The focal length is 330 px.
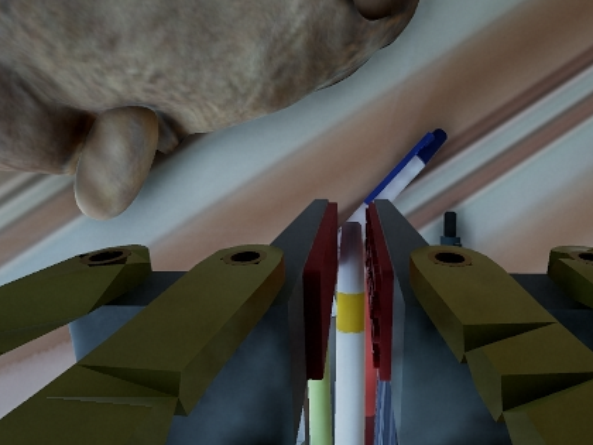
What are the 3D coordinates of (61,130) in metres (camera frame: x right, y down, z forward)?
(-0.095, -0.039, 0.154)

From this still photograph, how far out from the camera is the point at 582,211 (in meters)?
0.142

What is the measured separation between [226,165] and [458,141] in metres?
0.118

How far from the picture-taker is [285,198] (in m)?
0.170

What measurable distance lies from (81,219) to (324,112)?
136 mm

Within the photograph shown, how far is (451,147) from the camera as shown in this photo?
15.5 centimetres

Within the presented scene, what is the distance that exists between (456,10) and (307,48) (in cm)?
8.9

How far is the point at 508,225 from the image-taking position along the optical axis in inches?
5.87

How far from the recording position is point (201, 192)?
17.9cm

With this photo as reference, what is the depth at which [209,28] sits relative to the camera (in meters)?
0.128

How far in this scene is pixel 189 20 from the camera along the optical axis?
0.416 ft

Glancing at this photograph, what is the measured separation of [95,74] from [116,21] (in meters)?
0.020

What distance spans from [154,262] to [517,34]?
0.716 ft

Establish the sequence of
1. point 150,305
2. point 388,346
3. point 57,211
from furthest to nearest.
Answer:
point 57,211
point 388,346
point 150,305

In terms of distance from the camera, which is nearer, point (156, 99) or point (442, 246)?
point (442, 246)

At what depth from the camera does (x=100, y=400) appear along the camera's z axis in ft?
0.081

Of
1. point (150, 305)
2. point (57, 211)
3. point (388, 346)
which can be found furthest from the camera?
point (57, 211)

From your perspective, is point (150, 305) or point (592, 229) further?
point (592, 229)

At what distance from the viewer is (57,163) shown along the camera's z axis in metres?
0.163

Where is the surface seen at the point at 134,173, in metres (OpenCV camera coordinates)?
(-0.068, -0.022, 0.157)

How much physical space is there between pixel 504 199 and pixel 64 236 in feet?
0.736

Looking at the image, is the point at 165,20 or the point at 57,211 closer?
the point at 165,20

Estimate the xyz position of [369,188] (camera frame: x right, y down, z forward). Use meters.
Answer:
(0.038, -0.017, 0.162)
